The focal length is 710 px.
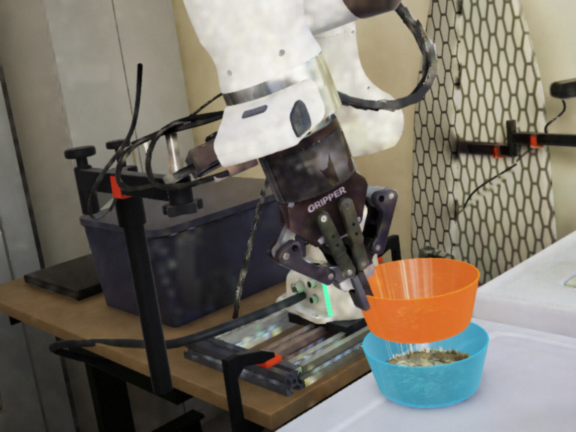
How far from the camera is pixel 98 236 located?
156.6cm

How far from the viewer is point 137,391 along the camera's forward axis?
7.684 feet

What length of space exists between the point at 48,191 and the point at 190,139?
494mm

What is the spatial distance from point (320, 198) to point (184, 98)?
6.143 ft

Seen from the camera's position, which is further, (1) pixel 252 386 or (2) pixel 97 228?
(2) pixel 97 228

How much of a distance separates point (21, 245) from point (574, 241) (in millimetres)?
1858

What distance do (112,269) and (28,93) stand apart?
36.92 inches

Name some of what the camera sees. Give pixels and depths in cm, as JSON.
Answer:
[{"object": "flat black box", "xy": [78, 277], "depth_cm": 182.9}, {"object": "orange bowl", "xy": [420, 301], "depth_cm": 60.9}, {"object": "blue bowl", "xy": [407, 381], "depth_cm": 63.4}, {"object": "oats", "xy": [428, 355], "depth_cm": 73.1}]

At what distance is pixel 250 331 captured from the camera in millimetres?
1309

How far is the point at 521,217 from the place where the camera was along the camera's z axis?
5.080 ft

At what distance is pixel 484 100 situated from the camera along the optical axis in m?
1.564

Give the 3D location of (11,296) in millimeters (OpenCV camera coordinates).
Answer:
(-707, 206, 1822)

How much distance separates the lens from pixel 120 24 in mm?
2207

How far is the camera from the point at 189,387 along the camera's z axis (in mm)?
1217

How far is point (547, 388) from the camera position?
654 mm

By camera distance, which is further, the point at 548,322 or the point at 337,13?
the point at 548,322

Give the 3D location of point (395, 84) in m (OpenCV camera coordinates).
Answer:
(0.273, -0.334, 1.807)

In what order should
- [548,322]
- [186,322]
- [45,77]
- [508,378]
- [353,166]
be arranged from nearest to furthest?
1. [353,166]
2. [508,378]
3. [548,322]
4. [186,322]
5. [45,77]
